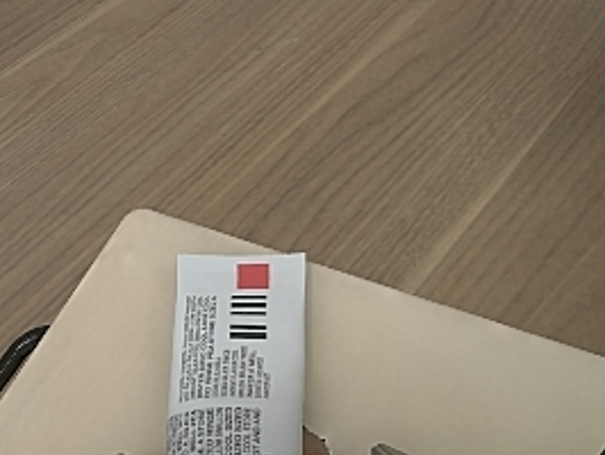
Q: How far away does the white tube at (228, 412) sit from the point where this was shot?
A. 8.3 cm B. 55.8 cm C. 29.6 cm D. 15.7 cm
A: D
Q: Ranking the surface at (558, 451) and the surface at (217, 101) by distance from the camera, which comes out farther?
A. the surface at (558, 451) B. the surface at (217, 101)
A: B
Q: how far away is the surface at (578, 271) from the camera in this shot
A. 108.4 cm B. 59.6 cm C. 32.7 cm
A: C
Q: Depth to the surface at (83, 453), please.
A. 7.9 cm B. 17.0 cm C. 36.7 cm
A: B
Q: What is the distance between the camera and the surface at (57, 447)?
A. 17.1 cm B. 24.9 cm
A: A
